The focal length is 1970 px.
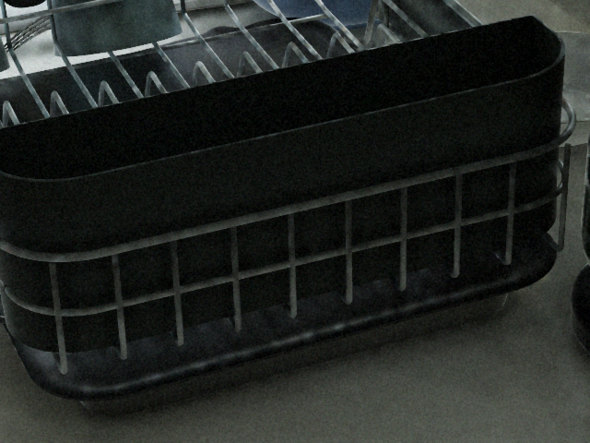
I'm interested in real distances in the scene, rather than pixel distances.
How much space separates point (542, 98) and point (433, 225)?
0.283 feet

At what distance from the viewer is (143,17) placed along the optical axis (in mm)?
1306

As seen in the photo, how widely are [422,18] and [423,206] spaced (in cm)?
25.2

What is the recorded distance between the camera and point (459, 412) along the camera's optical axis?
1.018 m

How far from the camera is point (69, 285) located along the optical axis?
3.176 feet

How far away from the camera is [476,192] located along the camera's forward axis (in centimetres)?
102.4

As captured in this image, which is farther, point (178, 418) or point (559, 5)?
point (559, 5)

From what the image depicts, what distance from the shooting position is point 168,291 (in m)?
0.976

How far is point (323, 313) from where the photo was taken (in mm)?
1064

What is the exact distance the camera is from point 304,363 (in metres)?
1.060

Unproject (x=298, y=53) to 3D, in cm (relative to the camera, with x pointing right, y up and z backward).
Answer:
(0.2, 10.4, -121.5)

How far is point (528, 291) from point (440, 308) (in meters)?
0.090

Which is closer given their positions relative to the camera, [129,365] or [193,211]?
[193,211]

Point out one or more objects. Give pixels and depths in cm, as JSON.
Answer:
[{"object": "dish rack", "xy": [389, 185], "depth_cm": 98.6}]

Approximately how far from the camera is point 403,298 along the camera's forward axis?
107.1cm

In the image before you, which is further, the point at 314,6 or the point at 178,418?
the point at 314,6

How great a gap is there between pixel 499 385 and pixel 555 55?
17.6cm

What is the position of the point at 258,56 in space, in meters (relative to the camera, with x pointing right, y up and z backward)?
(-0.025, 0.113, -1.356)
